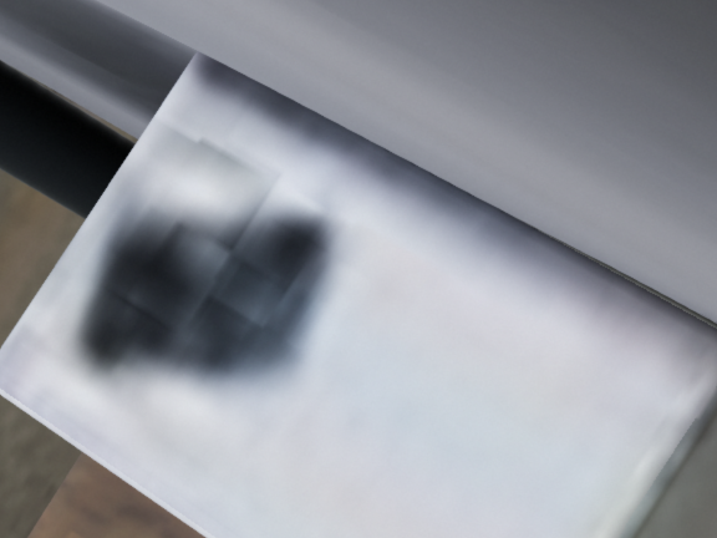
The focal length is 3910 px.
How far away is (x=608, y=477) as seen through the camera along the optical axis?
0.603 m

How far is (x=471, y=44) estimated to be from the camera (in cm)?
32.6

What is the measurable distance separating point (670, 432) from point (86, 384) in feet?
0.396

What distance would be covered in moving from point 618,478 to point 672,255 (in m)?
0.160

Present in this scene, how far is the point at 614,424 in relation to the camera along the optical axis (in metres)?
0.606

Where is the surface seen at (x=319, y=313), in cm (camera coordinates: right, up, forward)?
(-0.7, -0.7, 65.1)

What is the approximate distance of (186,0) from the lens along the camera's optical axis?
1.722ft

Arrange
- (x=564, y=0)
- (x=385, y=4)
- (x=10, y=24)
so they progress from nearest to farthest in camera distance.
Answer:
(x=564, y=0) → (x=385, y=4) → (x=10, y=24)

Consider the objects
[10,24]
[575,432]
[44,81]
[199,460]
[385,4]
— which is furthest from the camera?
[44,81]

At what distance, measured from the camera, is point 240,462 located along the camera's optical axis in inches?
25.46

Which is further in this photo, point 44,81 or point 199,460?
point 44,81

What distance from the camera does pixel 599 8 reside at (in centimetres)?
27.9

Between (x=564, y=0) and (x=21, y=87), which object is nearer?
(x=564, y=0)

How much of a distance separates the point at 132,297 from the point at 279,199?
0.032 metres

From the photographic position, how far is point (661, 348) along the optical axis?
60.7cm

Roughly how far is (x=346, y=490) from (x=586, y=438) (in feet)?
0.147

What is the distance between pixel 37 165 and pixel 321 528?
30.2 cm

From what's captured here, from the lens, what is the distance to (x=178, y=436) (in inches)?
25.87

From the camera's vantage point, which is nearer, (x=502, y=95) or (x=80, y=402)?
(x=502, y=95)

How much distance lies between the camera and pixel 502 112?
364mm

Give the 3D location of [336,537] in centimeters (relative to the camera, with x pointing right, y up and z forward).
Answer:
(-0.3, -4.3, 62.8)

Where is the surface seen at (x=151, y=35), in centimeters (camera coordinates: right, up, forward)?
(-4.0, 4.5, 75.3)

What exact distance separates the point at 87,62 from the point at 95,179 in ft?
0.422
